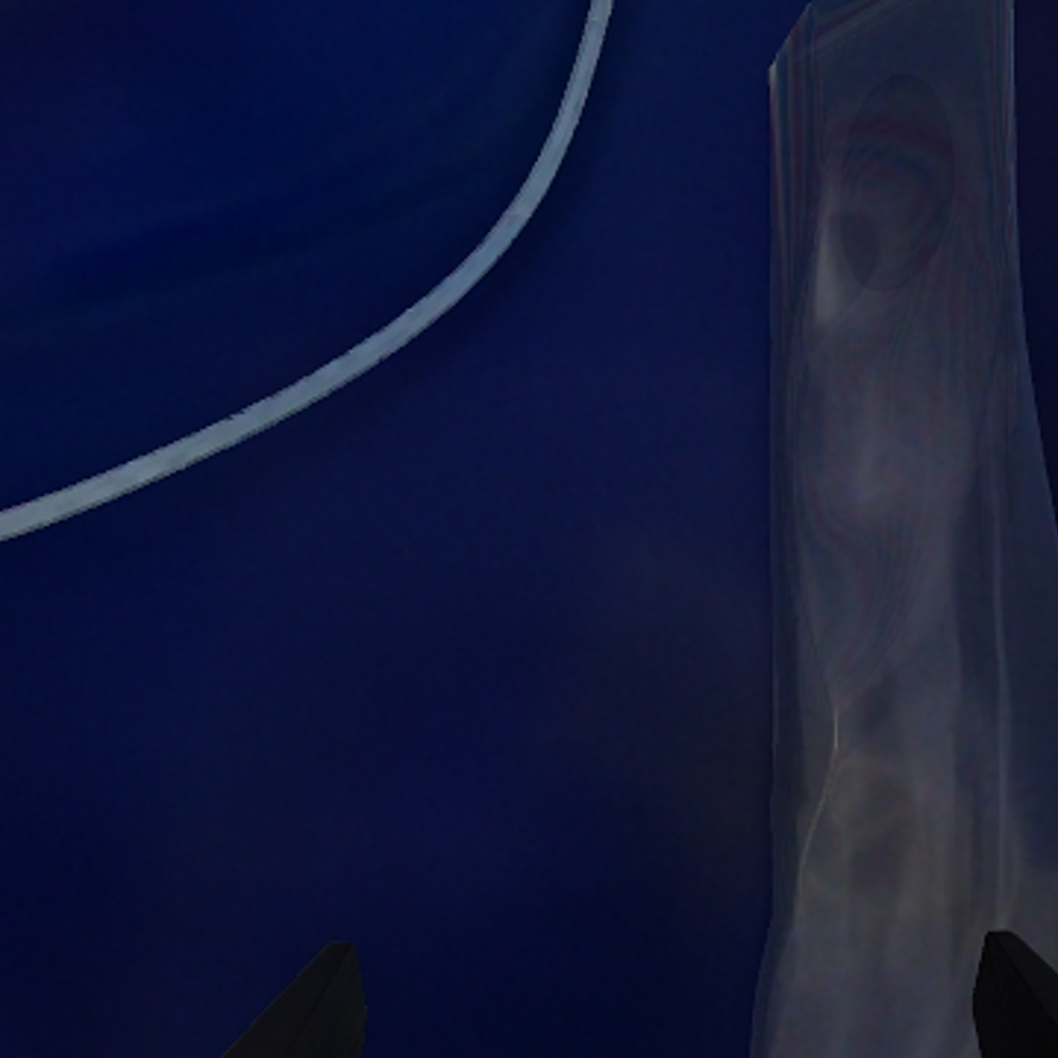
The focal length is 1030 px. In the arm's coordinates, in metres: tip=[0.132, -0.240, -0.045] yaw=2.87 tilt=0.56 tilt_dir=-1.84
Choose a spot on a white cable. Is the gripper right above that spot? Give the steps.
White cable: at (124, 474)
Going straight down, the gripper lands at: (661, 868)
Offset right in the image ≈ -0.075 m
Offset up in the image ≈ 0.064 m
Image right, in the arm's axes = (cos(yaw), sin(yaw)) = (cos(2.87), sin(2.87)) = (-0.963, 0.268)
Image up, in the arm's axes = (-sin(yaw), cos(yaw)) = (-0.268, -0.963)
Move = offset right × image right + offset up × image up = -0.075 × (-0.963, 0.268) + 0.064 × (-0.268, -0.963) = (0.055, -0.082) m
New position = tip + move = (0.132, -0.240) + (0.055, -0.082) = (0.187, -0.322) m
Distance to move = √(0.055² + (-0.082)²) = 0.099 m
Lined up (within 0.02 m)? 0.099 ≥ 0.02, so no
